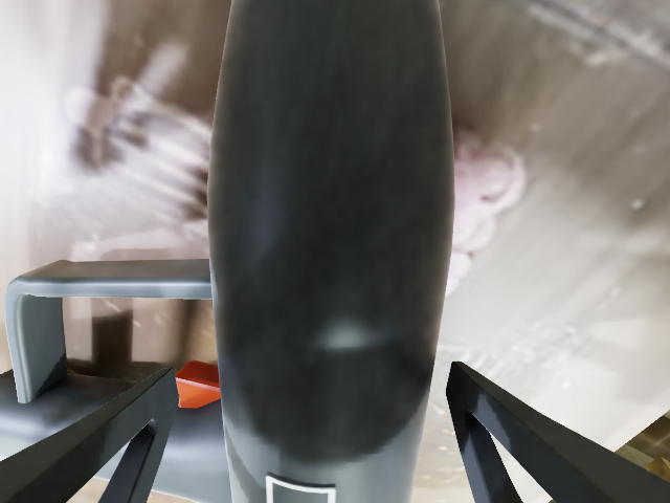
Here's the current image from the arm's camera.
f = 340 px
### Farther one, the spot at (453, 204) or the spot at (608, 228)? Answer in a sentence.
Ranking the spot at (453, 204) and the spot at (608, 228) by depth, the farther comes out as the spot at (608, 228).

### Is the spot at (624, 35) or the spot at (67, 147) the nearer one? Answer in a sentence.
Looking at the spot at (624, 35) and the spot at (67, 147), the camera sits closer to the spot at (624, 35).

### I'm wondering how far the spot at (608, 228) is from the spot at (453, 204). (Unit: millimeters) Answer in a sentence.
The straight-line distance between the spot at (453, 204) and the spot at (608, 228) is 79mm.

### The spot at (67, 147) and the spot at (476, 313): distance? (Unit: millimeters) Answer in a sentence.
Taking depth into account, the spot at (67, 147) and the spot at (476, 313) are 182mm apart.

